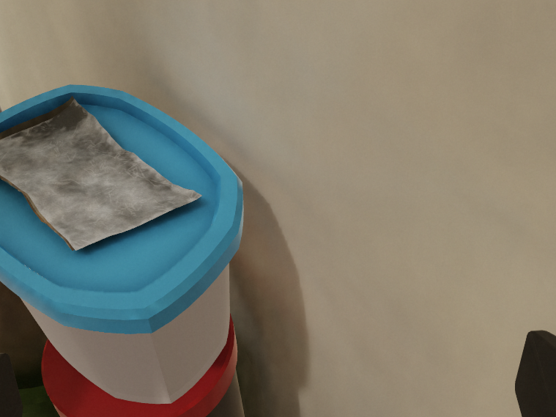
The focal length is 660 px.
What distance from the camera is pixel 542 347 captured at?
107mm

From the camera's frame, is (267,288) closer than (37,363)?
Yes

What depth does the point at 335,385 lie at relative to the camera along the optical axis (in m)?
0.334

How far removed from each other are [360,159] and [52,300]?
11.9cm

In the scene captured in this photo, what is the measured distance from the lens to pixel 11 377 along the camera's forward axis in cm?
11.3

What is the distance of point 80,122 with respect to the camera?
0.309 m

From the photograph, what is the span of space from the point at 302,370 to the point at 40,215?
17.0 centimetres

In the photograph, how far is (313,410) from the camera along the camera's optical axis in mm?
380

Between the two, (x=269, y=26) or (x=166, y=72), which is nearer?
(x=269, y=26)

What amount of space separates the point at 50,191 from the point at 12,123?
6.9cm

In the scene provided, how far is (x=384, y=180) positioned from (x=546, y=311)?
0.065 m

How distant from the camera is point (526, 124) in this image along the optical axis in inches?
6.23

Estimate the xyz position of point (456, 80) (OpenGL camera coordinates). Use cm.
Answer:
(4.6, 3.3, -17.1)

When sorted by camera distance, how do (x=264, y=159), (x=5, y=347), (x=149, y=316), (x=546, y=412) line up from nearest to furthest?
(x=546, y=412)
(x=149, y=316)
(x=264, y=159)
(x=5, y=347)

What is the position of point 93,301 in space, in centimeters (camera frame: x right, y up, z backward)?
(-6.5, -3.3, -23.0)

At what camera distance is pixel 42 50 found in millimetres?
526

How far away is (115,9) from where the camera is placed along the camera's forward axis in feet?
1.153

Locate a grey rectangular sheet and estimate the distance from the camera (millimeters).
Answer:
(67, 182), 277 millimeters
